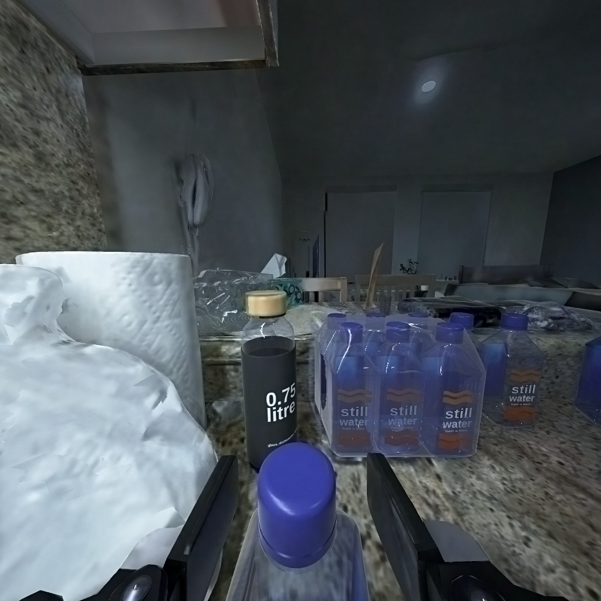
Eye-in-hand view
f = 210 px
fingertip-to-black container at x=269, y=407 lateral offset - left 3.9 centimeters
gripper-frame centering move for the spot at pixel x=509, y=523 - right 21.1 centimeters and down 15.0 centimeters
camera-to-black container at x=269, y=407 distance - 26.1 centimeters
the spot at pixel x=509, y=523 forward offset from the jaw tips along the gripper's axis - 12.1 centimeters
